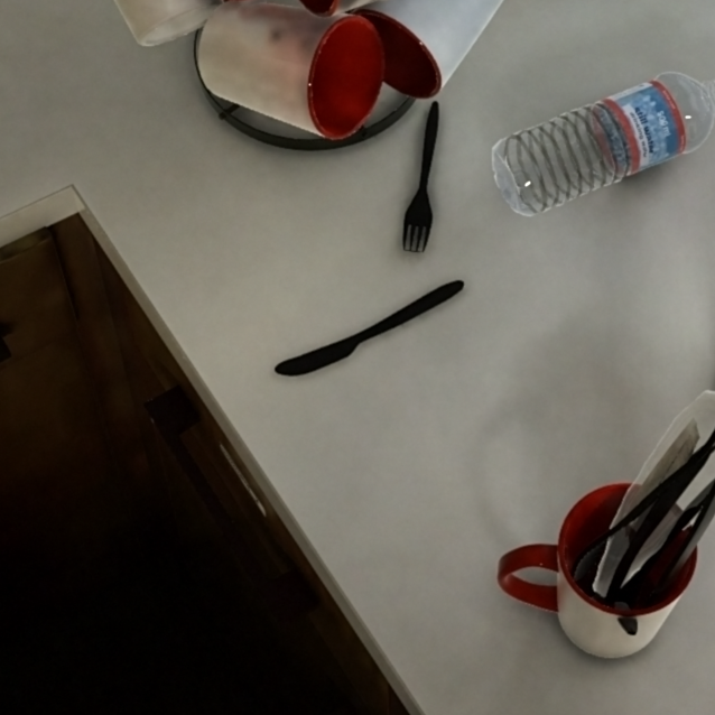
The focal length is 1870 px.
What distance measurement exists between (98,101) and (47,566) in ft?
2.151

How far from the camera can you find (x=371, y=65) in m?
1.355

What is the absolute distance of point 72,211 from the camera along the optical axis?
58.67 inches

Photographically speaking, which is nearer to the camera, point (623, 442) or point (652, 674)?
point (652, 674)

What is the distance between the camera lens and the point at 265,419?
136.5cm

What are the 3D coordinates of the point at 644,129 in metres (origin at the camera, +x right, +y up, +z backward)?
(0.219, 0.173, -1.414)

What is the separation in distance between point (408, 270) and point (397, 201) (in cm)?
6.4

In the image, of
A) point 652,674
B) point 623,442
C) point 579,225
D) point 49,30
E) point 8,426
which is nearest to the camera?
point 652,674

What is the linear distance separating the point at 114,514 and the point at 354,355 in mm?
664

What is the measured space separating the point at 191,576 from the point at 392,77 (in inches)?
32.80

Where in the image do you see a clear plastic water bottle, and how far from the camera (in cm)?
(562, 156), 146.5 cm

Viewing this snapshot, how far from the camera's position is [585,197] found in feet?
4.769

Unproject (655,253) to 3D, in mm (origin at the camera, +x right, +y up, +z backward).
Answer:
(228, 79, -1429)

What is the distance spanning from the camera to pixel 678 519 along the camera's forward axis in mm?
1194

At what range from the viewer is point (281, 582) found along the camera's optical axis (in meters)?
1.424

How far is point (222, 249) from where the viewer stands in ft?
4.707

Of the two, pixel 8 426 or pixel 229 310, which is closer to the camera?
pixel 229 310

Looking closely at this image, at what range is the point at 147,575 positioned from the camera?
2232 millimetres
